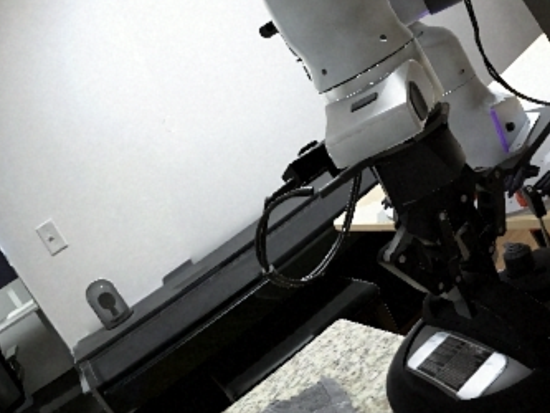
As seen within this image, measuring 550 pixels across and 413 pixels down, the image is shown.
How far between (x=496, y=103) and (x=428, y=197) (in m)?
0.49

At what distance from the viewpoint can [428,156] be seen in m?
0.35

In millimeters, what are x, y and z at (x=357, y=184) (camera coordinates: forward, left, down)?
(572, -95, -25)

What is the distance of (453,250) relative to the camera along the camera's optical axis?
385 millimetres

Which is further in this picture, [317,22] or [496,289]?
[496,289]

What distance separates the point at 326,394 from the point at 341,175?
1.184 feet

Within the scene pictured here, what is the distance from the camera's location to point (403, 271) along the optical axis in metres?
0.37

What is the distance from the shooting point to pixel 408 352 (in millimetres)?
480

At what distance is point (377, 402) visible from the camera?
0.56 m

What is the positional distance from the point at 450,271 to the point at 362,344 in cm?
32.9

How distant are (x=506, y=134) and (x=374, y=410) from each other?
0.50 metres

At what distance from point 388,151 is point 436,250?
102mm

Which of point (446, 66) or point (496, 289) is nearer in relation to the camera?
point (496, 289)

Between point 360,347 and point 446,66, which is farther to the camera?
point 446,66

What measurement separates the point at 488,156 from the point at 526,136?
88mm

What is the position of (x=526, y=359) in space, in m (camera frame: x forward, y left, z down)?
(0.356, -0.204, 0.120)

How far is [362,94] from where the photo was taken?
1.087ft

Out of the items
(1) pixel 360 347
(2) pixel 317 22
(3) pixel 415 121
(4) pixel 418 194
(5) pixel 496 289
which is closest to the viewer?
(3) pixel 415 121

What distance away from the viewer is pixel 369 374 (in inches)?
24.22

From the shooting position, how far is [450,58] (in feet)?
2.44

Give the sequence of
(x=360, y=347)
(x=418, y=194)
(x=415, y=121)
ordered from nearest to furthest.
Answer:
(x=415, y=121)
(x=418, y=194)
(x=360, y=347)

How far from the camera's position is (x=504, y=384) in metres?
0.36

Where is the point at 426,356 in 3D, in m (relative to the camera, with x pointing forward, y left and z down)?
(0.449, -0.148, 0.140)
